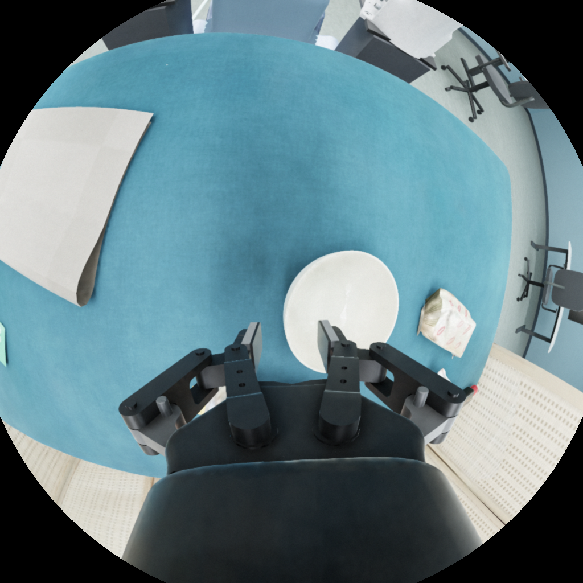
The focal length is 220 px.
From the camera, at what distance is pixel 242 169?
0.627ft

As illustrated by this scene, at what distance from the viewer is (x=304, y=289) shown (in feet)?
0.744

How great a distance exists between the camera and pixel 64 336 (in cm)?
16.7

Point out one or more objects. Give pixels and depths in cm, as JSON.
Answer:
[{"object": "beige package", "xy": [455, 320], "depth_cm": 27.0}, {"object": "placemat", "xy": [69, 202], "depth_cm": 13.6}]

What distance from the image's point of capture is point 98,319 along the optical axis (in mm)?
180

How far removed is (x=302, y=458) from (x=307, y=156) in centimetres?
24.6

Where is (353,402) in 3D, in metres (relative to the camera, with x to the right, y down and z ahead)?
(0.019, 0.033, 0.058)

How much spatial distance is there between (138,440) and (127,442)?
31.7 cm

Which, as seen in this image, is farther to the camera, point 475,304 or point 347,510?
point 475,304

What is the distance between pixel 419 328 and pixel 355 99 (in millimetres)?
341

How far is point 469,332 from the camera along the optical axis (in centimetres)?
29.6

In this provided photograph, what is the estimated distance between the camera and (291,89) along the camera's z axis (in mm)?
178

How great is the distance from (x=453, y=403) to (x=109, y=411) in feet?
1.232

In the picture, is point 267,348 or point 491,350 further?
point 491,350

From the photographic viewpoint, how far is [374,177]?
0.228m

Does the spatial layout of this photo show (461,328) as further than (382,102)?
Yes

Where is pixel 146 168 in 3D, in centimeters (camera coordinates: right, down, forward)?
(-14.8, -12.5, 16.4)

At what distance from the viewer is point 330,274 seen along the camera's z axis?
0.230 metres
